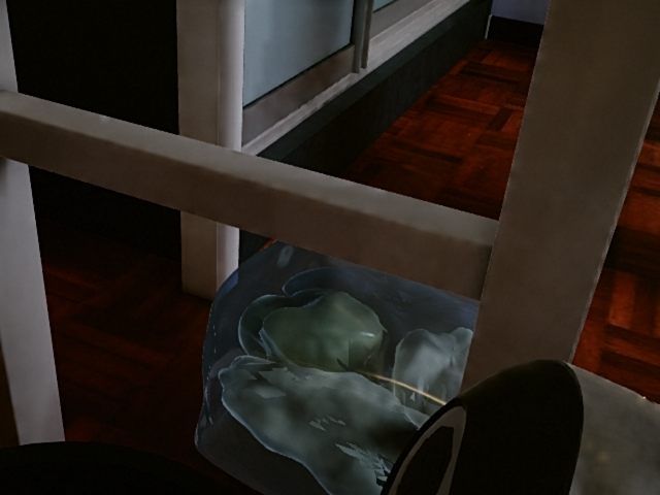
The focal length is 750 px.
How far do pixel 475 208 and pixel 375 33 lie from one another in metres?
0.455

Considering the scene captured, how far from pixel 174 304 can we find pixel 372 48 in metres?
0.682

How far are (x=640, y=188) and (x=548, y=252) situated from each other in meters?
0.924

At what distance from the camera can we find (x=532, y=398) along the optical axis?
197 mm

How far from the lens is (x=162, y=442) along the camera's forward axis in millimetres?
622

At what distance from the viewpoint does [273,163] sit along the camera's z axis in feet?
1.257

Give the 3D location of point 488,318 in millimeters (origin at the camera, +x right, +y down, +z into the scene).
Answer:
(71, 32, 337)

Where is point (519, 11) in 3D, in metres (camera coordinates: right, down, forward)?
(0.451, -0.561, 1.779)

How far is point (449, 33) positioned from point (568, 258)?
4.083ft

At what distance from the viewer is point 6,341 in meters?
0.503

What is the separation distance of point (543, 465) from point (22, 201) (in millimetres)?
398

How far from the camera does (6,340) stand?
0.502 metres

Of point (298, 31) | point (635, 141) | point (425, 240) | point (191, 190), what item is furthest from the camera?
point (298, 31)

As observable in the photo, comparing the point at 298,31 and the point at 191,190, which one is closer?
the point at 191,190

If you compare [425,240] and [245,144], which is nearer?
[425,240]

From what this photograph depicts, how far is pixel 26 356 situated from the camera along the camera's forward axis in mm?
526

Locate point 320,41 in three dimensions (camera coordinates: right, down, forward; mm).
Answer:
(-13, -281, 1020)

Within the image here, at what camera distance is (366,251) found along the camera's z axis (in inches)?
14.01

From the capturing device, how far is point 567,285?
0.314 m

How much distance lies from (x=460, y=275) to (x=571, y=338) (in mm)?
55

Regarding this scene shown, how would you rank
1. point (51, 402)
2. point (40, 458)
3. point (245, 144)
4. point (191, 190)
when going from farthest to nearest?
1. point (245, 144)
2. point (51, 402)
3. point (40, 458)
4. point (191, 190)

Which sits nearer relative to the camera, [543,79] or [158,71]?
[543,79]

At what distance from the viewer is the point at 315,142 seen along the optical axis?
0.960m
